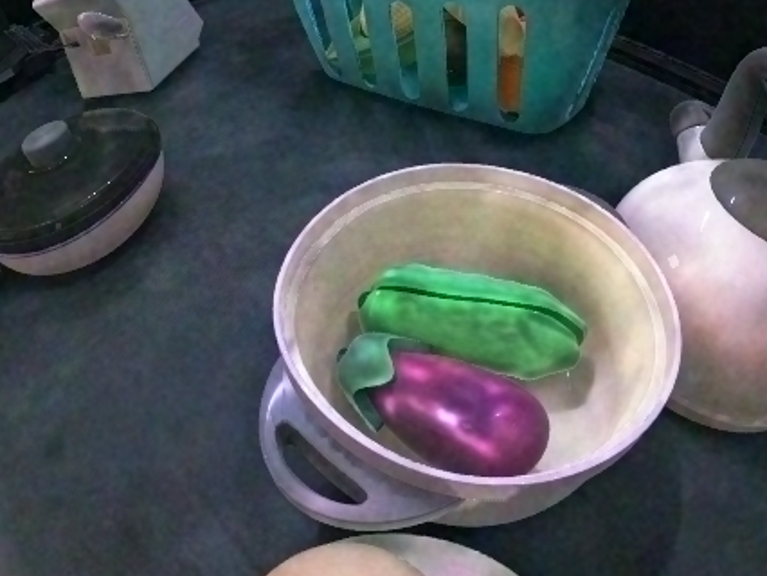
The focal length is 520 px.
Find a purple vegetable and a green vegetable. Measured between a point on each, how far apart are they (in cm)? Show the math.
Purple vegetable: at (411, 404), depth ~ 15.0 cm
Green vegetable: at (476, 326), depth ~ 16.7 cm
Difference across the image ~ 3.2 cm
Depth difference = 16.7 - 15.0 = 1.7 cm
Total distance = sqrt(difference across the image**2 + depth difference**2) = sqrt(3.2**2 + 1.7**2) = 3.6 cm
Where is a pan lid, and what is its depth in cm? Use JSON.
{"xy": [71, 157], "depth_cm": 22.4}
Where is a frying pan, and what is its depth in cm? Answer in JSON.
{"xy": [143, 202], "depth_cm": 23.4}
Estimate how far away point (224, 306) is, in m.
0.218
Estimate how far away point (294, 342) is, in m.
0.142
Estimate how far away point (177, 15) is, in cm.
36.2
